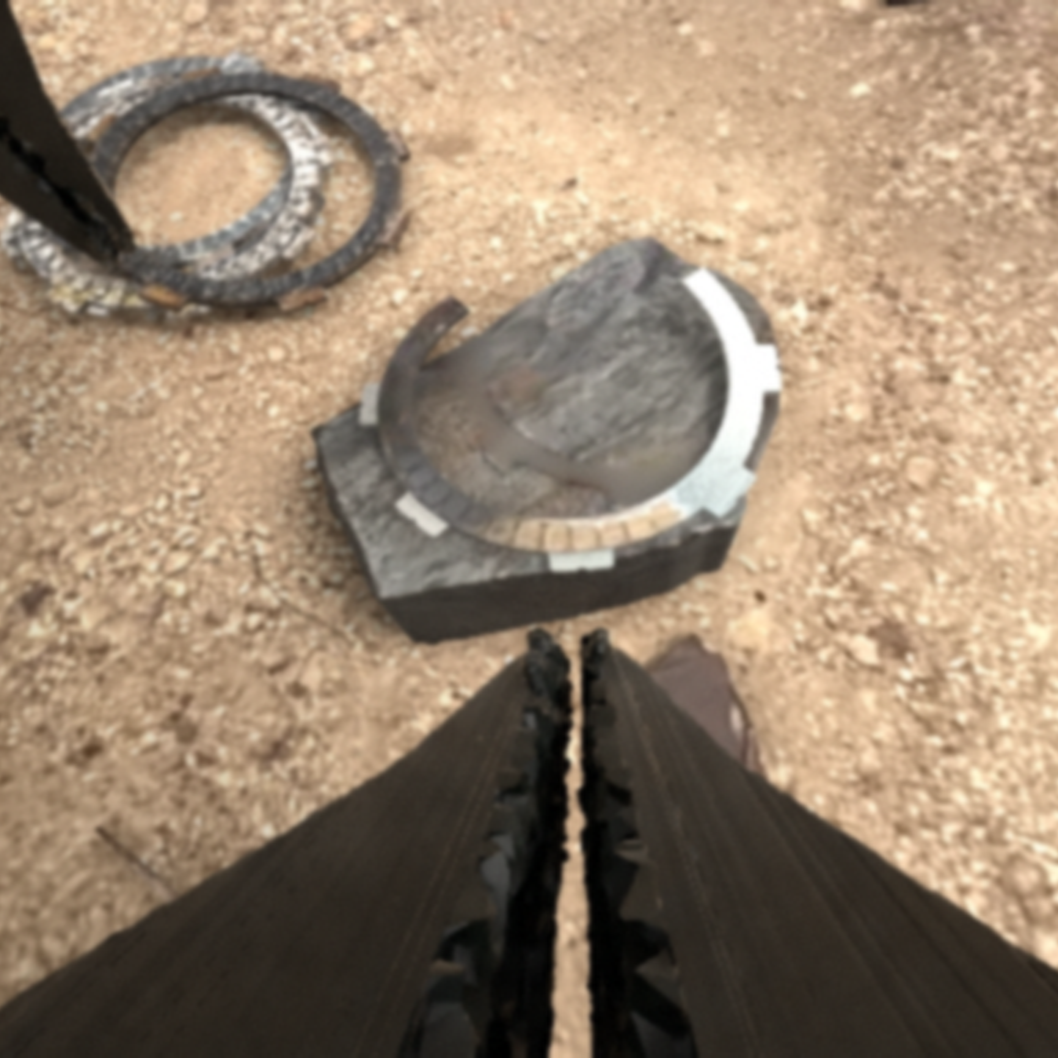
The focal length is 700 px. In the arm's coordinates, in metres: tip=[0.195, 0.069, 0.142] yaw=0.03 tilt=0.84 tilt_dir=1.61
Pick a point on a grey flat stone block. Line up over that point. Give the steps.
Grey flat stone block: at (524, 406)
Where the gripper would land: (586, 771)
Error right in the image ≈ -0.017 m
Error up in the image ≈ 0.099 m
Image right, in the arm's axes = (cos(yaw), sin(yaw)) = (cos(0.03), sin(0.03)) = (1.000, 0.030)
Image up, in the arm's axes = (-sin(yaw), cos(yaw)) = (-0.030, 1.000)
Move = error right × image right + error up × image up = -0.017 × (1.000, 0.030) + 0.099 × (-0.030, 1.000) = (-0.020, 0.098) m
Target = tip + move = (0.195, 0.069) + (-0.020, 0.098) = (0.175, 0.167) m
Length of the move = √((-0.020)² + 0.098²) = 0.100 m
Already lined up (within 0.02 m)? 0.100 ≥ 0.02, so no
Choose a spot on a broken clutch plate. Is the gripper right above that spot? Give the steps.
Broken clutch plate: at (588, 538)
Where the gripper would land: (586, 771)
Error right in the image ≈ 0.002 m
Error up in the image ≈ 0.053 m
Image right, in the arm's axes = (cos(yaw), sin(yaw)) = (cos(0.03), sin(0.03)) = (1.000, 0.030)
Image up, in the arm's axes = (-sin(yaw), cos(yaw)) = (-0.030, 1.000)
Move = error right × image right + error up × image up = 0.002 × (1.000, 0.030) + 0.053 × (-0.030, 1.000) = (0.000, 0.053) m
Target = tip + move = (0.195, 0.069) + (0.000, 0.053) = (0.195, 0.122) m
Length of the move = √(0.000² + 0.053²) = 0.053 m
Lined up (within 0.02 m)? 0.053 ≥ 0.02, so no
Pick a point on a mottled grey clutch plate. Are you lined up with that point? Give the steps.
Mottled grey clutch plate: at (188, 254)
Where the gripper would land: (586, 771)
Error right in the image ≈ -0.147 m
Error up in the image ≈ 0.182 m
Image right, in the arm's axes = (cos(yaw), sin(yaw)) = (cos(0.03), sin(0.03)) = (1.000, 0.030)
Image up, in the arm's axes = (-sin(yaw), cos(yaw)) = (-0.030, 1.000)
Move = error right × image right + error up × image up = -0.147 × (1.000, 0.030) + 0.182 × (-0.030, 1.000) = (-0.152, 0.178) m
Target = tip + move = (0.195, 0.069) + (-0.152, 0.178) = (0.043, 0.247) m
Length of the move = √((-0.152)² + 0.178²) = 0.234 m
Lined up (within 0.02 m)? 0.234 ≥ 0.02, so no
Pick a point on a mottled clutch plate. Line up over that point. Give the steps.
Mottled clutch plate: at (301, 150)
Where the gripper would land: (586, 771)
Error right in the image ≈ -0.109 m
Error up in the image ≈ 0.228 m
Image right, in the arm's axes = (cos(yaw), sin(yaw)) = (cos(0.03), sin(0.03)) = (1.000, 0.030)
Image up, in the arm's axes = (-sin(yaw), cos(yaw)) = (-0.030, 1.000)
Move = error right × image right + error up × image up = -0.109 × (1.000, 0.030) + 0.228 × (-0.030, 1.000) = (-0.116, 0.225) m
Target = tip + move = (0.195, 0.069) + (-0.116, 0.225) = (0.079, 0.294) m
Length of the move = √((-0.116)² + 0.225²) = 0.253 m
Already lined up (within 0.02 m)? 0.253 ≥ 0.02, so no
